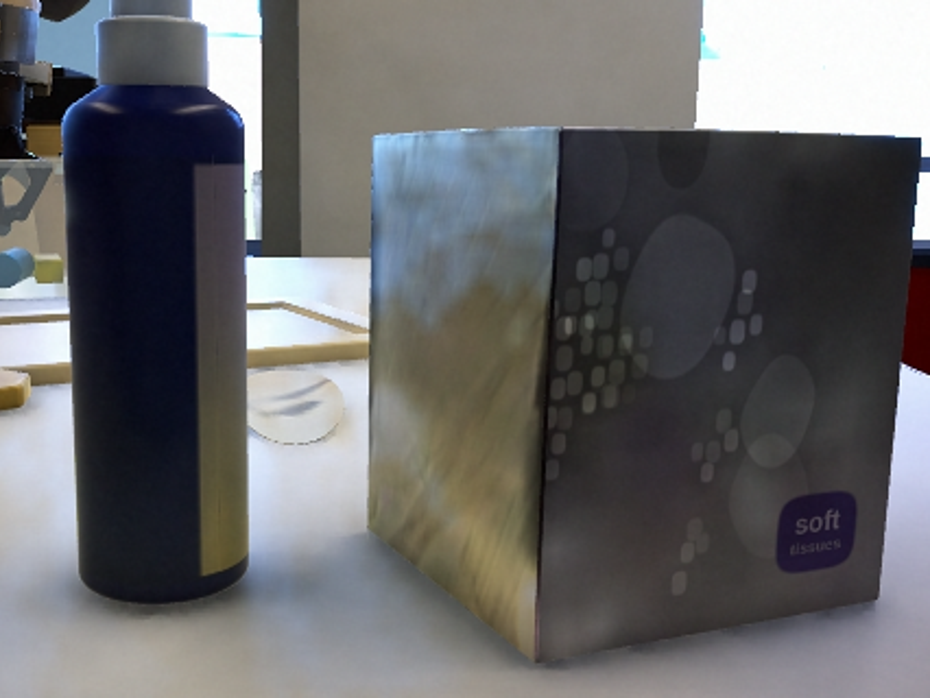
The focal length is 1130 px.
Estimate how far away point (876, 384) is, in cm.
31.1
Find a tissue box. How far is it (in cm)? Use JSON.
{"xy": [747, 326], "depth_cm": 29.1}
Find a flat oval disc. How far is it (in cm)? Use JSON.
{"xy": [271, 400], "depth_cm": 56.9}
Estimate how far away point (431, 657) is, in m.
0.29
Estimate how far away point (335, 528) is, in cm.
38.4
